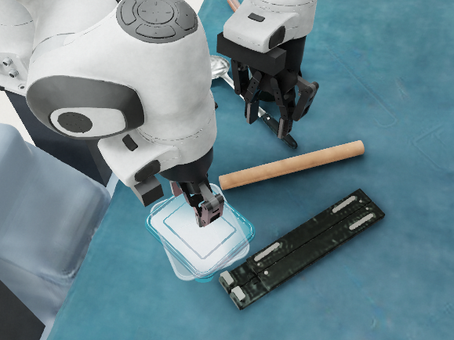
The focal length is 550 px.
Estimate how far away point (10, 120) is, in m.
1.955
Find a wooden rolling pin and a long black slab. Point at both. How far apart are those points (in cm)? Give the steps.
Wooden rolling pin: pixel (257, 173), depth ≈ 91.2 cm
Long black slab: pixel (255, 275), depth ≈ 82.8 cm
Offset in the image plane ≈ 15.6 cm
Depth offset = 91.2 − 82.8 = 8.4 cm
Straight-line distance = √(offset in the image plane² + depth offset²) = √(15.6² + 8.4²) = 17.7 cm
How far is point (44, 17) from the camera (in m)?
0.541
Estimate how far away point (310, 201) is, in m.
0.901
